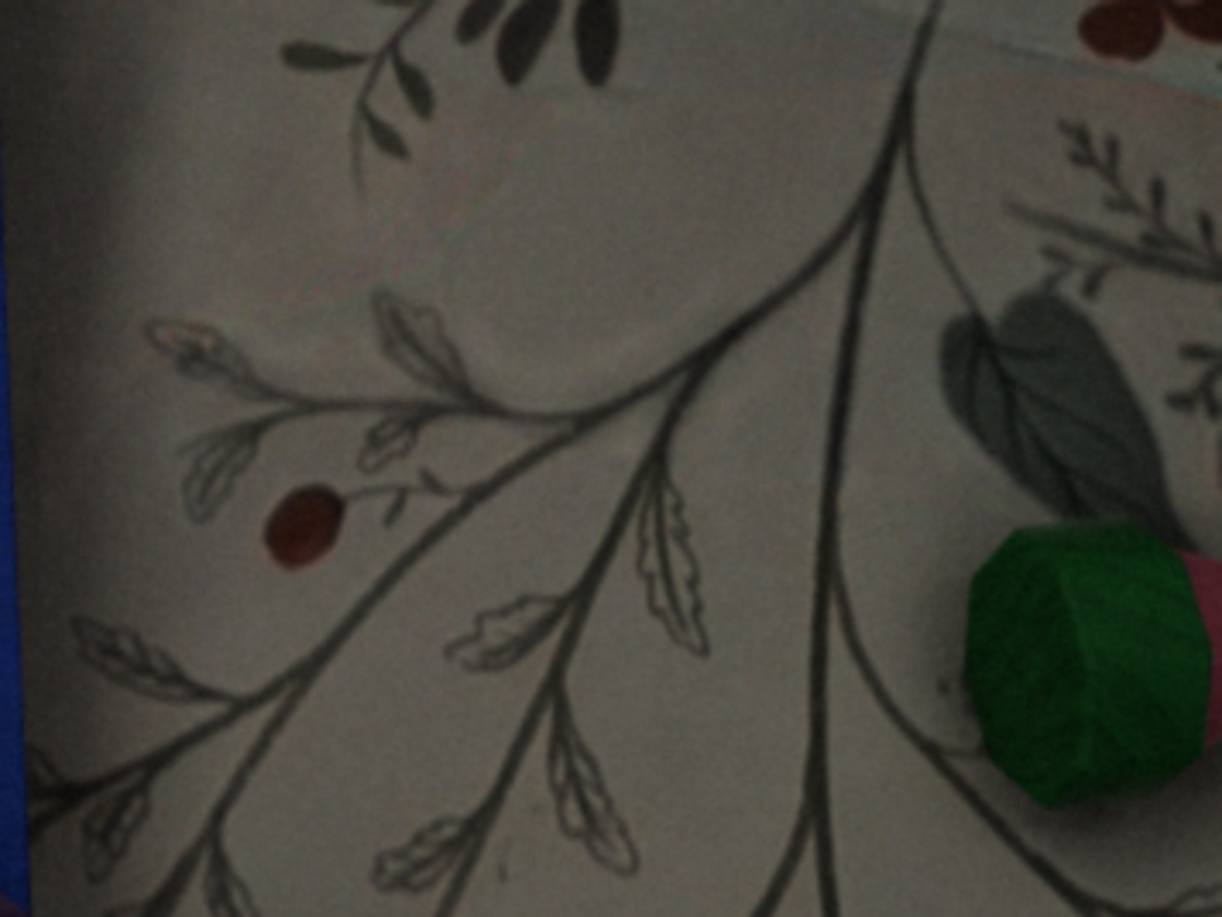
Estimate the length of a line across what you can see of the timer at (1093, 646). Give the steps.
True span ≈ 2.4 cm
Endpoints: (1093, 519), (1093, 802)
Span in pixels = 802 - 519 = 283 px
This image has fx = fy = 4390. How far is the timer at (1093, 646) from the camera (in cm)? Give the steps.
Distance = focal length × true span / span in pixels = 4390 × 2.4 / 283 = 37.2 cm
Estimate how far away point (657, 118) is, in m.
0.393
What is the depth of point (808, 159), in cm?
39.5
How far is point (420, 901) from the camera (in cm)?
36.0
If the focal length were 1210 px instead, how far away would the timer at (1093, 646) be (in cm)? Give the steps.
Distance = focal length × true span / span in pixels = 1210 × 2.4 / 283 = 10.3 cm
